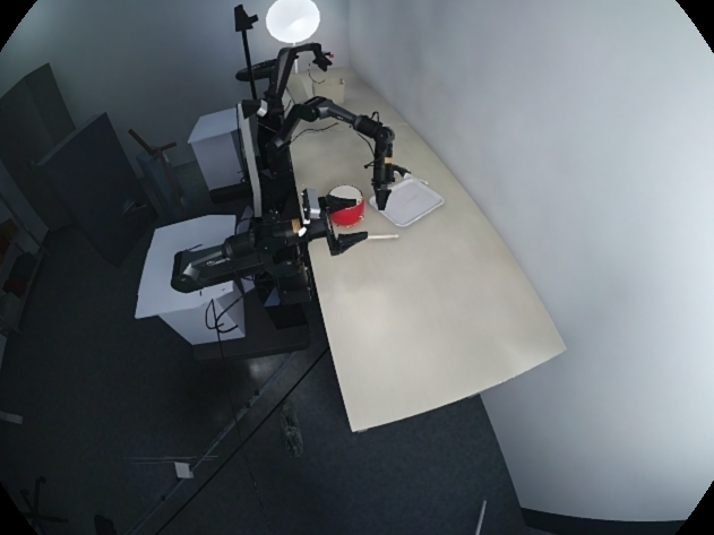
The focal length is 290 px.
1. Check whether the point at (189, 393) lies at a greater depth than the white tray @ (398, 205).
Yes.
2. Would you say the point at (524, 330) or the point at (235, 448) is farther from the camera?
The point at (235, 448) is the farther one.
3. How far does the camera sit from the point at (235, 442)? [cm] Round it.
118cm, roughly.
4. For this image, determine the depth of the point at (128, 308). [cm] Round it.
Maybe 160cm.
5. What depth does the camera see the point at (450, 442) at? [cm] Round it.
Roughly 120cm from the viewpoint.
6. Give me the depth of the point at (137, 419). [cm] Round it.
Close to 117cm.
7. What distance separates the white tray @ (398, 205) from the point at (450, 442)? [cm] Round it.
Roughly 117cm in a straight line.
